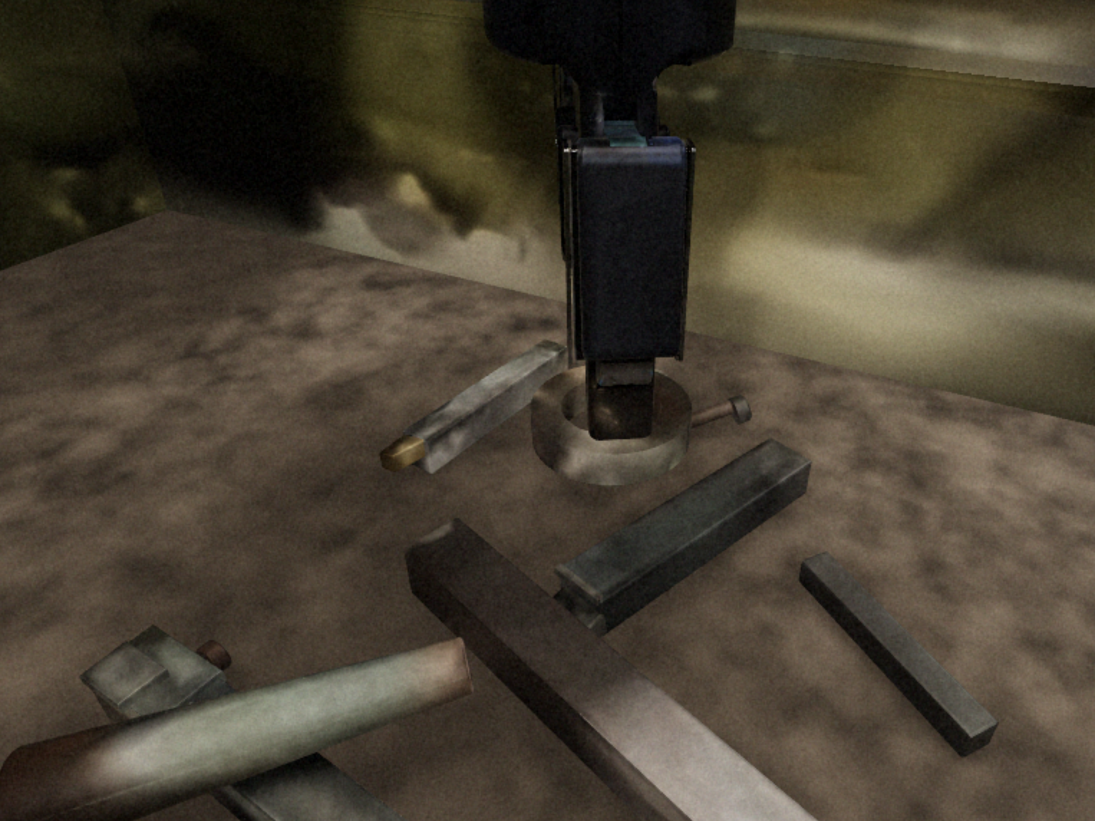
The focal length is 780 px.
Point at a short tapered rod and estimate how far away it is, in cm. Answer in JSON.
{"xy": [184, 765], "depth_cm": 16.2}
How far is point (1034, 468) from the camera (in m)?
0.32
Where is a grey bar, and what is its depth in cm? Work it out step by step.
Pixel: (724, 511)
Edges: (663, 502), (706, 563)
Size in the image = sqrt((706 - 663)**2 + (563 - 502)**2) = 75 px
Actual size ~ 2.5 cm
Distance from the camera = focal length * actual size / size in the image = 780 * 2.5 / 75 = 26.0 cm
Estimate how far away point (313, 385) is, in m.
0.35
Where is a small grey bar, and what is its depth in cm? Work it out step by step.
Pixel: (850, 606)
Edges: (802, 562), (985, 745)
Size in the image = sqrt((985 - 802)**2 + (745 - 562)**2) = 259 px
Actual size ~ 7.3 cm
Distance from the camera = focal length * actual size / size in the image = 780 * 7.3 / 259 = 22.0 cm
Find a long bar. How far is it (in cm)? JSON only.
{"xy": [722, 815], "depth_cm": 17.4}
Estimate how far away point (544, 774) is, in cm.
20.4
